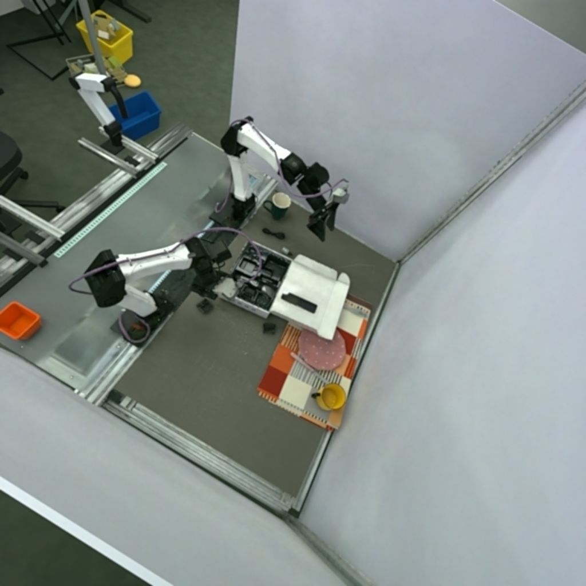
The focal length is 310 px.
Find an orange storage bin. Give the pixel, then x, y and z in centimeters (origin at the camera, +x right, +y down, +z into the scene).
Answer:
(14, 320), at (-92.4, 9.2, 104.3)

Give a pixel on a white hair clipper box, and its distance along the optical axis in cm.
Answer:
(298,296), 128.1 cm

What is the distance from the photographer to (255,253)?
132.7cm

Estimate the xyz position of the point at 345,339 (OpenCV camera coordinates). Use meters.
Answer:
(0.222, 0.196, 1.319)

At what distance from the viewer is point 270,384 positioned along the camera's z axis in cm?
116.7

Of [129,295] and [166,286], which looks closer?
[129,295]

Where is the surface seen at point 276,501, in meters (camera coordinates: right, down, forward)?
(-0.055, 0.701, 1.059)

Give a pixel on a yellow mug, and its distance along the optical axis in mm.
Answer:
(332, 395), 1200 mm

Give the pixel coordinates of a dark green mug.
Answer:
(278,211)

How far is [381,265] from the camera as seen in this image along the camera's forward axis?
1.539 m

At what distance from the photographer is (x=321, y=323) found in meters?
1.252

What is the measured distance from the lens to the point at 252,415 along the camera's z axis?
43.67 inches

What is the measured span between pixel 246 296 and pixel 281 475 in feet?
2.109

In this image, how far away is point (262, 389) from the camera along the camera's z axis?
1.152m

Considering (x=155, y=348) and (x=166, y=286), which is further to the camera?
(x=166, y=286)

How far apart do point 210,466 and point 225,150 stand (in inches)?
42.89

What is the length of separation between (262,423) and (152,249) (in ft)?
2.641

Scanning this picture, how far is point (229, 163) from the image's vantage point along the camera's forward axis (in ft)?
5.150

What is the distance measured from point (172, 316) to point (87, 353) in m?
0.293

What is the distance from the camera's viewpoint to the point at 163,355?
1.122 meters

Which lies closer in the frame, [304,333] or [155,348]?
[155,348]
